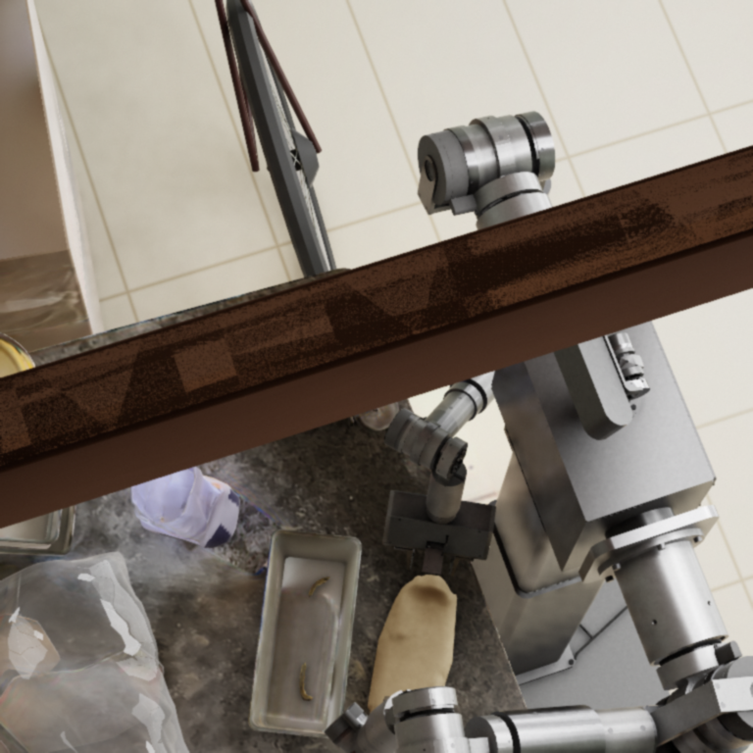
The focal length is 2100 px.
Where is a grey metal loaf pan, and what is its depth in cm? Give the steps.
Pixel: (315, 642)
Edge pixels: (293, 734), (316, 533)
Size in pixels = sqrt((316 - 293)^2 + (734 - 533)^2) = 202 px
True size: about 29.2 cm
Depth = focal length * true size / size in pixels = 2100 * 29.2 / 202 = 303.6 cm
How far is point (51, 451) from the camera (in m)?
1.29
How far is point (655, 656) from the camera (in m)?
2.54
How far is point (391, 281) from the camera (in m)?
1.33
